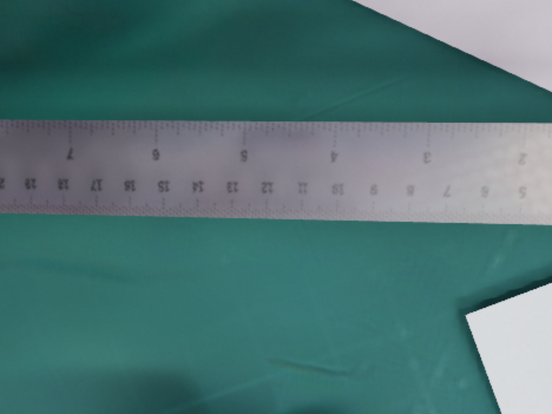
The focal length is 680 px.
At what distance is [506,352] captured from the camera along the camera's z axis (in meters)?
0.256

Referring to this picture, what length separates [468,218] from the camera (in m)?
0.203

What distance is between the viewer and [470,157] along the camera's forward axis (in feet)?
0.662

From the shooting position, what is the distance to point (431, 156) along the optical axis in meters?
0.201

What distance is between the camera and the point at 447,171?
0.202m

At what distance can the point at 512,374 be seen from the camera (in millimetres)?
258

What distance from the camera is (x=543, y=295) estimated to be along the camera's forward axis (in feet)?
0.836

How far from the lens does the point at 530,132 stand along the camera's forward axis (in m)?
0.202
